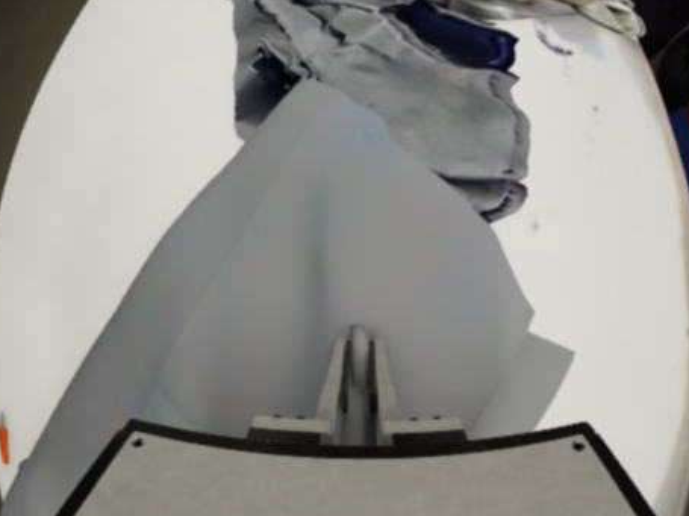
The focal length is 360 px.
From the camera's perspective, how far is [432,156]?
0.44 metres

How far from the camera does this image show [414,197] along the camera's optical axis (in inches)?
8.76

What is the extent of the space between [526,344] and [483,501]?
177mm

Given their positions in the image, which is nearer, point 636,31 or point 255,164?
point 255,164

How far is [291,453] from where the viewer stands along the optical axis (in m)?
0.09

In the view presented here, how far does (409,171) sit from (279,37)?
0.39 metres

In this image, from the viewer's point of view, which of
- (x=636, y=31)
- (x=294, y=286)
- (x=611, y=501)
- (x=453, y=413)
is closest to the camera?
(x=611, y=501)

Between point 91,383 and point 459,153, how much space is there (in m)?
0.49

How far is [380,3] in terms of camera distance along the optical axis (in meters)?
0.42

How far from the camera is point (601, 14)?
538 mm

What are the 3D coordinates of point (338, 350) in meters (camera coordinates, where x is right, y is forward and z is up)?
(-0.003, 0.177, -0.046)

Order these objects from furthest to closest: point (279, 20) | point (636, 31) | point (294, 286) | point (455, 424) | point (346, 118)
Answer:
point (636, 31) → point (279, 20) → point (346, 118) → point (294, 286) → point (455, 424)

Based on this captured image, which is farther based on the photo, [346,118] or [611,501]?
[346,118]

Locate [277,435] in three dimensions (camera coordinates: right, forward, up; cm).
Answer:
(-2.1, 10.4, -5.6)

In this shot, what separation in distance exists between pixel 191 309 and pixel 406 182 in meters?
0.18

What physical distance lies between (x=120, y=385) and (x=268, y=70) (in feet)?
1.49

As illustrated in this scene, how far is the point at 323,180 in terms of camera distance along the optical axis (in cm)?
25.6

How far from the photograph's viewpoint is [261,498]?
7.7cm

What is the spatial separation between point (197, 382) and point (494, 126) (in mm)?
446

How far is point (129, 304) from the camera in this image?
0.961 feet

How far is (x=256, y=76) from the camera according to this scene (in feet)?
1.59

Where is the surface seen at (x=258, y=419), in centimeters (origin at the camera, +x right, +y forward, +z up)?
(-2.9, 11.1, -5.4)
